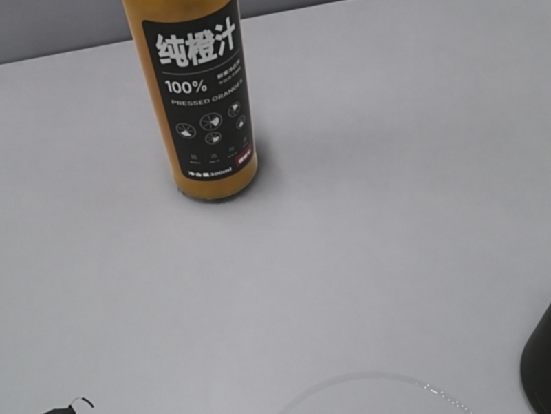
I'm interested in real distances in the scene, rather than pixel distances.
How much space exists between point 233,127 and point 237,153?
0.78 inches

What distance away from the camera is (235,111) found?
0.300 metres

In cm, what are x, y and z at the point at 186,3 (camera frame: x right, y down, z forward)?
(-3.8, -8.7, 24.2)

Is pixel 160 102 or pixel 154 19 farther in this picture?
pixel 160 102

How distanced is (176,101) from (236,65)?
35 mm

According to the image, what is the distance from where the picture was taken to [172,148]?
0.317 metres

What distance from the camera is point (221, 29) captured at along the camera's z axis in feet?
0.851

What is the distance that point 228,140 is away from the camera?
0.310m

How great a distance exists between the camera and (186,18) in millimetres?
247

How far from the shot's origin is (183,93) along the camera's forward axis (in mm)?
278

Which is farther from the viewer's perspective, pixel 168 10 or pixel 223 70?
pixel 223 70

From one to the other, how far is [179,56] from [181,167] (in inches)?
3.15

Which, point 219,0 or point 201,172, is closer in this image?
point 219,0

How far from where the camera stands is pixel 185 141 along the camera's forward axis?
12.02 inches

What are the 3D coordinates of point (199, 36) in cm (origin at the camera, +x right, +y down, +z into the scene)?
(-3.4, -7.6, 25.5)

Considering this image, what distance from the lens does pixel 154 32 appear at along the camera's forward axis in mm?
253
